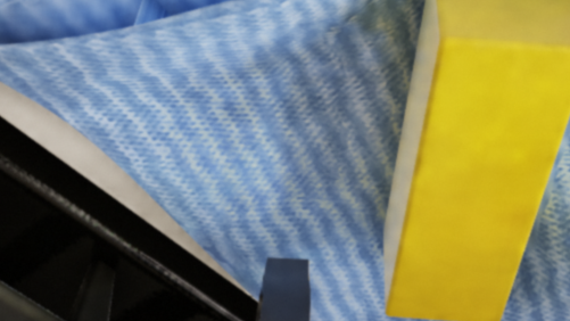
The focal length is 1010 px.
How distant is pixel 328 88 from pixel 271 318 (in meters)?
0.091

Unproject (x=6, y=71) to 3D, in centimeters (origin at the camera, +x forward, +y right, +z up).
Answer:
(21.5, -6.0, 1.9)

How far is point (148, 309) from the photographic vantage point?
29.4cm

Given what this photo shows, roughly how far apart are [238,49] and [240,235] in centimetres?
6.5

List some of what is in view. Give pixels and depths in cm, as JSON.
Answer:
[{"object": "yellow block", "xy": [479, 81], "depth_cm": 18.4}]

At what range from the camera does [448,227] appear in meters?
0.212

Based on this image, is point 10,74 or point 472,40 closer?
point 472,40

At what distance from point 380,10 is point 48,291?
0.469 feet

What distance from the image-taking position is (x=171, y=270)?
285 millimetres

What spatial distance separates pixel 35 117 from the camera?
24.0cm

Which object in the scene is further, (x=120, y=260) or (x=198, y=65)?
(x=120, y=260)

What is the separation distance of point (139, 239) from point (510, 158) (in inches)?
4.76

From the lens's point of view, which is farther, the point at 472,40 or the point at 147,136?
the point at 147,136

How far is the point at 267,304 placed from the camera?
5.69 inches

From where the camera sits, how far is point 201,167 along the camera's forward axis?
0.243 m

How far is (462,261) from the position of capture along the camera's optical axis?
21.9cm

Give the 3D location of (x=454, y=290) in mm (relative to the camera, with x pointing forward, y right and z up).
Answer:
(227, 38, -29)

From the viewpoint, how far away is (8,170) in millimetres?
259
